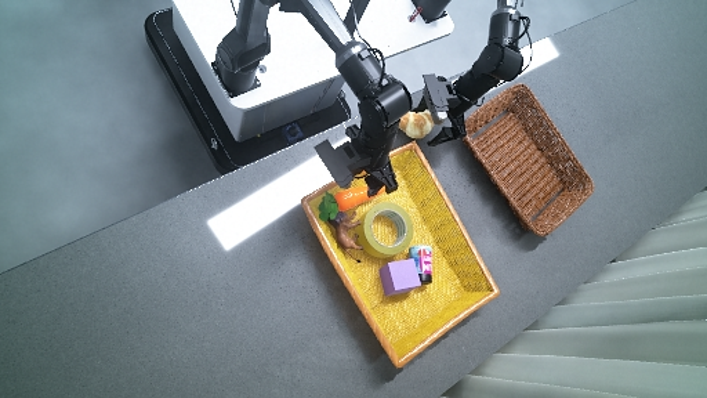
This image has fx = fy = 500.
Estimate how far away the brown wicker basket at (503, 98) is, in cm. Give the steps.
True span ≈ 32.5 cm
Edges: (487, 101), (568, 218)
Span in the image = sqrt((568 - 487)^2 + (218 - 101)^2) = 142 px
Depth = focal length * true span / span in the image = 500 * 32.5 / 142 = 114.4 cm
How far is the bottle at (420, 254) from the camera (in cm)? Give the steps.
True span ≈ 5.7 cm
Edges: (420, 244), (420, 273)
Span in the image = 273 - 244 = 29 px
Depth = focal length * true span / span in the image = 500 * 5.7 / 29 = 98.3 cm
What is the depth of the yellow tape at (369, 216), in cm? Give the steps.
True span ≈ 11.5 cm
Edges: (362, 245), (408, 215)
Span in the image = sqrt((408 - 362)^2 + (245 - 215)^2) = 55 px
Depth = focal length * true span / span in the image = 500 * 11.5 / 55 = 104.5 cm
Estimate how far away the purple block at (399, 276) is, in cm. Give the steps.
True span ≈ 7.7 cm
Edges: (381, 281), (418, 272)
Span in the image = sqrt((418 - 381)^2 + (281 - 272)^2) = 38 px
Depth = focal length * true span / span in the image = 500 * 7.7 / 38 = 101.3 cm
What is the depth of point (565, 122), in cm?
130.2
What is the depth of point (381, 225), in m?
1.05
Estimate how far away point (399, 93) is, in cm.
73.3
